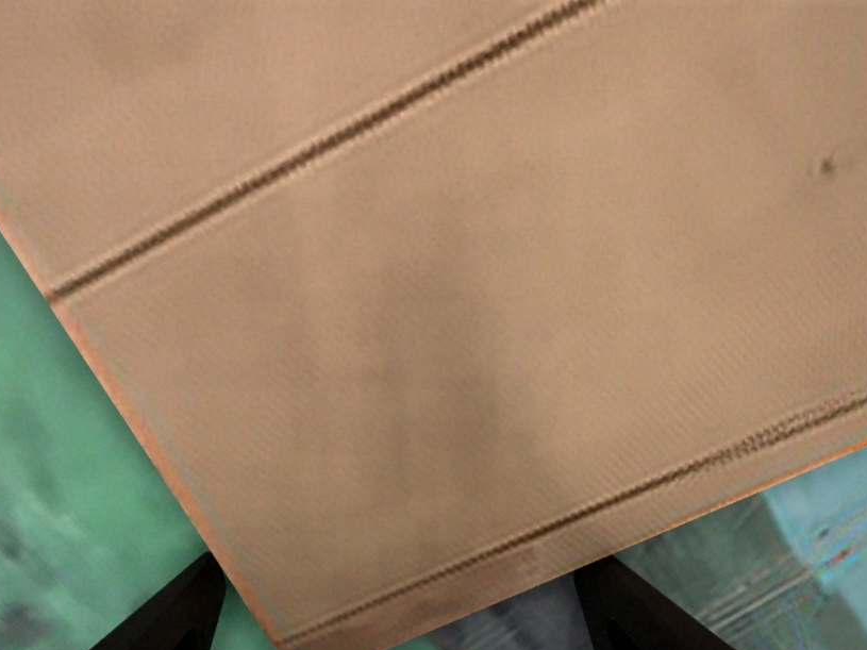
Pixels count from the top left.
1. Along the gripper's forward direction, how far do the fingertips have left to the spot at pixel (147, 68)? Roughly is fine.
1cm.
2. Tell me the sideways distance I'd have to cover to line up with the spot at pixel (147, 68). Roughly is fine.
4cm to the left.
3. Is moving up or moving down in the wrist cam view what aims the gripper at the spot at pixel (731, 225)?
Up.
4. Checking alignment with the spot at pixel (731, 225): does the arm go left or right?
Right.
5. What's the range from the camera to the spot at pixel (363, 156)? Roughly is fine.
7cm.
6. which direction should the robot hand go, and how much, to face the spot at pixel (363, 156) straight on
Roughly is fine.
1cm to the left and 9cm up.
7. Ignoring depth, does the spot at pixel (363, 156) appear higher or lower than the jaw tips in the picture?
Higher.
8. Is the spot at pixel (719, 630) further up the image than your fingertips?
No.
